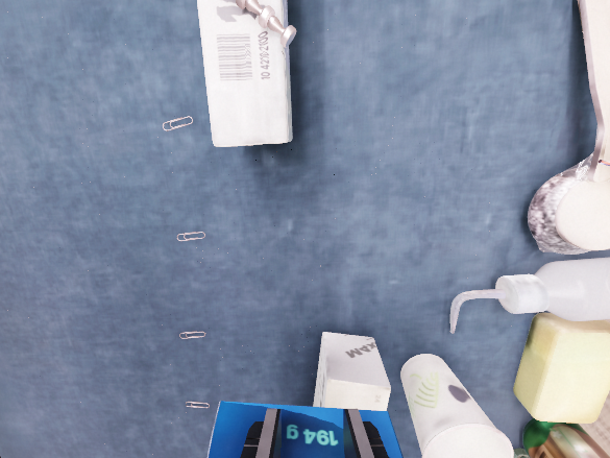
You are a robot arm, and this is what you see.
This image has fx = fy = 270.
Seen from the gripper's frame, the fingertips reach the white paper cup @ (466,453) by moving 14.7 centimetres right, 10.9 centimetres down and 13.7 centimetres forward.
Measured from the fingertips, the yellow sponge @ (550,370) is 27.9 centimetres away.
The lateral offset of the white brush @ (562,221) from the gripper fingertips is 21.0 centimetres right.
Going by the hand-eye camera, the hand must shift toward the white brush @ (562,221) up.
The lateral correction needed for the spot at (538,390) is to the right.
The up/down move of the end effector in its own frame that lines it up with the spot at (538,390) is 6.4 centimetres down.
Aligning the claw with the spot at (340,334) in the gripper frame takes 3.5 centimetres right and 1.4 centimetres down.
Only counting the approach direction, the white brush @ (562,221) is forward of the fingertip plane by 9.0 centimetres.
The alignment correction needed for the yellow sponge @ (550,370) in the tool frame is 23.6 centimetres right and 4.0 centimetres down.
